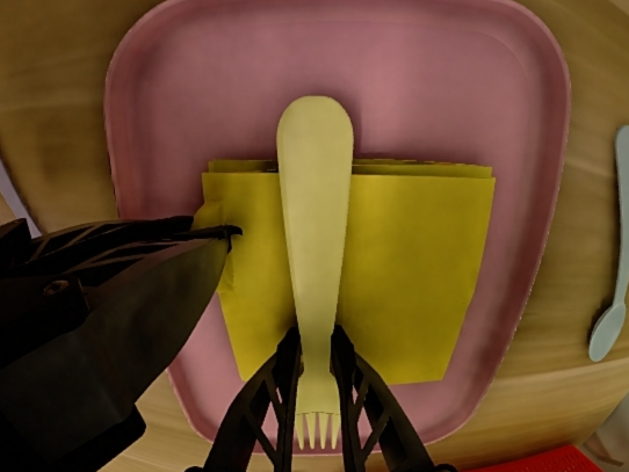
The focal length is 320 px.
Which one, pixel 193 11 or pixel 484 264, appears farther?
pixel 484 264

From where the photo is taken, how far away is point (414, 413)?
0.17m

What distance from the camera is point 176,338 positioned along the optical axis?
7.0 centimetres

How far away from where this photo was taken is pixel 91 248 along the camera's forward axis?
7.3 cm

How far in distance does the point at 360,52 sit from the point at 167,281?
91mm

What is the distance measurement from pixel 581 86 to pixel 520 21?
1.95 inches

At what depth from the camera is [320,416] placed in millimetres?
141

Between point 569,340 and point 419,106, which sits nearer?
point 419,106

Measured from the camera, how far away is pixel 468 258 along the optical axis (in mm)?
103

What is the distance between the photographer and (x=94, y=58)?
0.10 meters

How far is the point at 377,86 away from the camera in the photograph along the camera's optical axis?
0.332 ft

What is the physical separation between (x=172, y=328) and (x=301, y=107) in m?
0.07

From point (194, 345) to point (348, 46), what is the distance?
0.486ft

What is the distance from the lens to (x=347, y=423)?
7.9cm

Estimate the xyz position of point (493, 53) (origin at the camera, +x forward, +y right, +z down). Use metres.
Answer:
(0.093, 0.066, -0.067)

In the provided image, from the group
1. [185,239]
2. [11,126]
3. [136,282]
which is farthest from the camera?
[11,126]

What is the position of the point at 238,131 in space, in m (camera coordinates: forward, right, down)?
(0.108, -0.027, -0.037)
